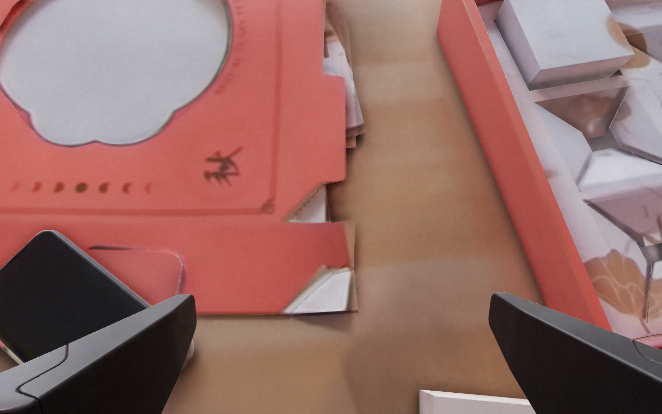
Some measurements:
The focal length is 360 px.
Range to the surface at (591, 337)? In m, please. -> 0.074 meters
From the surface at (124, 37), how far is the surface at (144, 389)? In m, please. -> 0.386 meters
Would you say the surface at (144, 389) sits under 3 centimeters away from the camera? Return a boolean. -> false
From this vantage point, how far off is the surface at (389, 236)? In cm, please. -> 29.9 centimeters
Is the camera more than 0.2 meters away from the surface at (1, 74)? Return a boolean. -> true
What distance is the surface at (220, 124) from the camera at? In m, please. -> 0.315 meters
